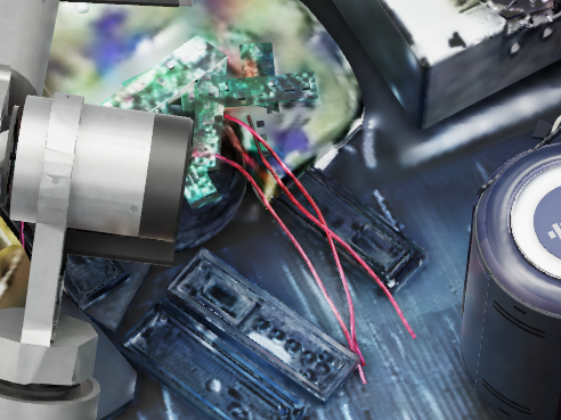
> 9 feet: is the circuit board near (262,59) farther than that from the camera? Return a boolean.
False
> Tell me the distance from the viewpoint to the black plastic panel near (219,304). [feet]
About 5 feet.
> Pixel (122,40) is how far from the camera? [feet]
About 5 feet.
> Give an estimate of the distance between the circuit board near (262,59) and the dark round speaker near (557,301). [feet]
About 1 foot.
> depth from camera for the dark round speaker near (557,301)
[feet]
About 5 feet.
> How far away does pixel (308,398) sit from the point where this was shot? [feet]
About 5 feet.
> Looking at this photo, what's the depth of pixel (377,280)? [feet]
About 5 feet.
> depth of pixel (381,44)
[feet]
About 5 feet.
